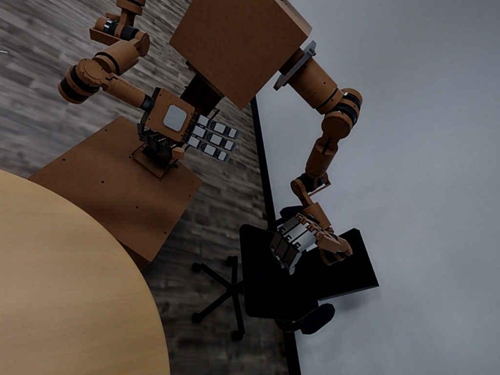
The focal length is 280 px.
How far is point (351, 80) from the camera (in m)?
2.195
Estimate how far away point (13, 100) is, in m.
1.539
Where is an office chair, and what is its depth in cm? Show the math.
Location: (275, 294)
Edges: (255, 226), (297, 330)
Span in the image = √((297 - 255)² + (330 - 226)²) = 112 px
Real span ≈ 53.3 cm
Depth = focal length × real span / span in the image = 280 × 53.3 / 112 = 133.2 cm
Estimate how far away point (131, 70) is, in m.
2.293
